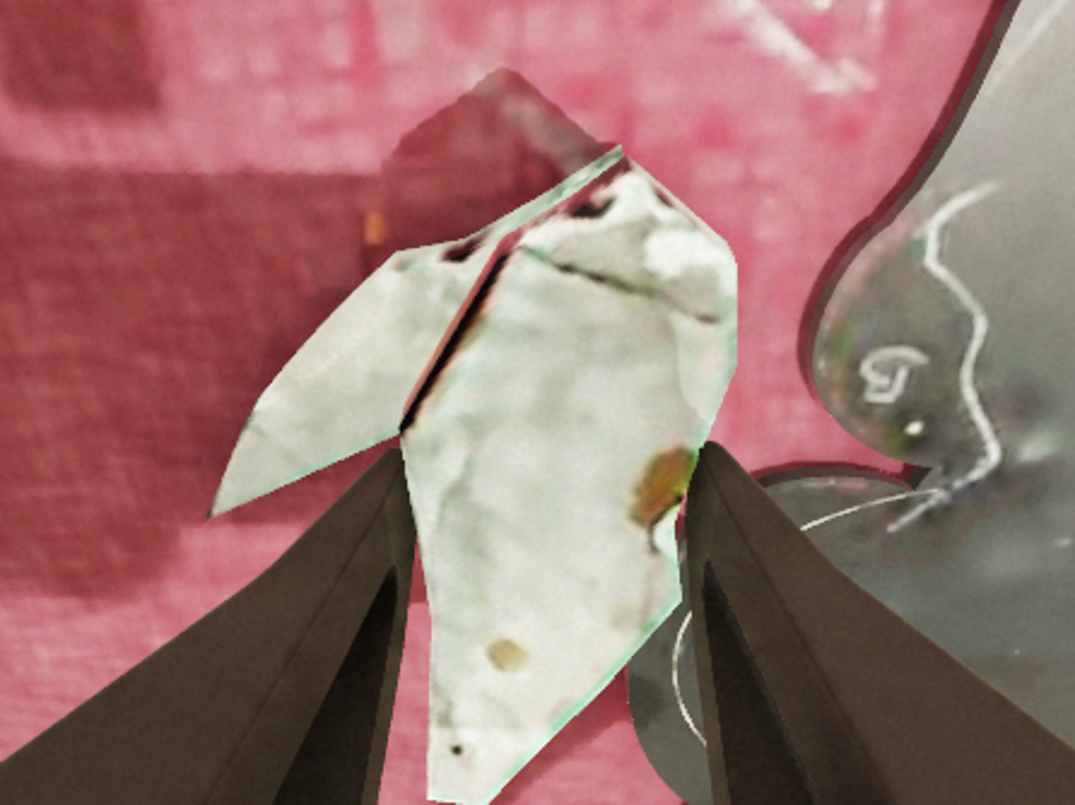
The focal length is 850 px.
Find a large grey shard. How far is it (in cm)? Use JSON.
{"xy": [608, 275], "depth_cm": 9.5}
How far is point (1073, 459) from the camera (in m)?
0.149
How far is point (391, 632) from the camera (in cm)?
10.1
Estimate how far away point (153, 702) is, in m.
0.060
